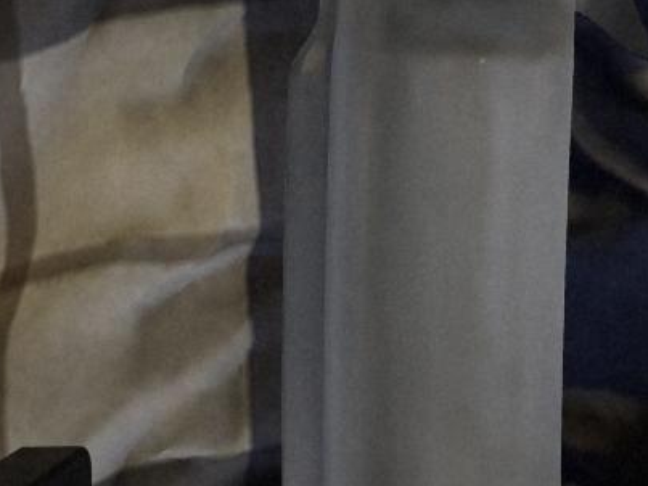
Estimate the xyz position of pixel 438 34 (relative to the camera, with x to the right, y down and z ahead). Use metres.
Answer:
(0.011, -0.020, 0.099)

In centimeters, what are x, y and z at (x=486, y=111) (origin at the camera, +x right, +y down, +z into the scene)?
(1.5, -1.2, 9.7)

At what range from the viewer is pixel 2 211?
1.127 ft

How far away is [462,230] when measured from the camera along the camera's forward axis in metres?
0.098

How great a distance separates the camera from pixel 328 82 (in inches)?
4.76

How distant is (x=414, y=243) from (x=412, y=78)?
0.051 ft

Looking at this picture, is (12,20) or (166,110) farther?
(166,110)

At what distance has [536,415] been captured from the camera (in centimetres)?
10.1

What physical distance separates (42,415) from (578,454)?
0.159m

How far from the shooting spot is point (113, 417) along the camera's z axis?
324 millimetres

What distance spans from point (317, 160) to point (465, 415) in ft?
0.121

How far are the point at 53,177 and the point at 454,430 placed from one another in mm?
261

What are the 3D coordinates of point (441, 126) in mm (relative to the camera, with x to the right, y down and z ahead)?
(11, -11, 98)

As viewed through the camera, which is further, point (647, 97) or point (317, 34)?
point (647, 97)

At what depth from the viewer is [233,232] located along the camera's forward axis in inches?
12.85

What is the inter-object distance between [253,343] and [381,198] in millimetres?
237

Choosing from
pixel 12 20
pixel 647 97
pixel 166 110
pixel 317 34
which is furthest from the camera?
pixel 166 110

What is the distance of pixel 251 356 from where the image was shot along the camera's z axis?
0.336 metres

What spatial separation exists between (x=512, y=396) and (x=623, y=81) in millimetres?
194

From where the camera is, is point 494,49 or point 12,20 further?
point 12,20

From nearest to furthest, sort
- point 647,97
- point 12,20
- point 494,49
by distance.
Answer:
point 494,49
point 647,97
point 12,20

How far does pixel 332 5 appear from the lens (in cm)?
12.1

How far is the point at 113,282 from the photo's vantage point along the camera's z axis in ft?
1.052
